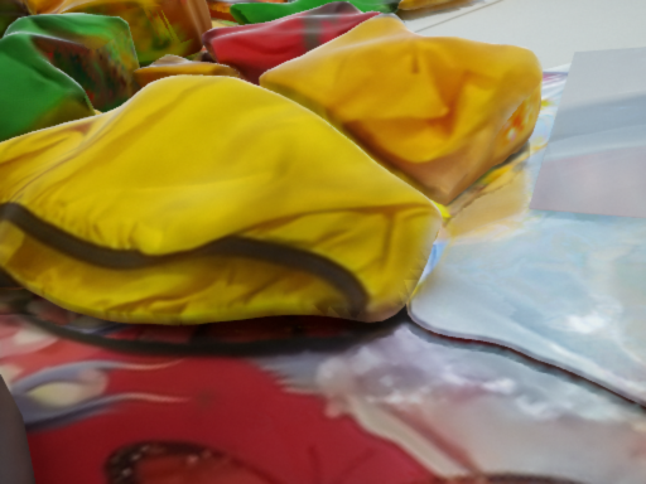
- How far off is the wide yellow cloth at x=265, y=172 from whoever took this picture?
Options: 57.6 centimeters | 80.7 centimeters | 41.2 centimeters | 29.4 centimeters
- 29.4 centimeters
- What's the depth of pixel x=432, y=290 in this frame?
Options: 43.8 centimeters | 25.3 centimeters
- 25.3 centimeters
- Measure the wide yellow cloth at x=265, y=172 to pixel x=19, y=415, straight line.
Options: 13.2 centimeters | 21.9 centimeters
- 13.2 centimeters
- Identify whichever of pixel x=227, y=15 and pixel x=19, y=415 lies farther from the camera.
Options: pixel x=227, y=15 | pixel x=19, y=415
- pixel x=227, y=15
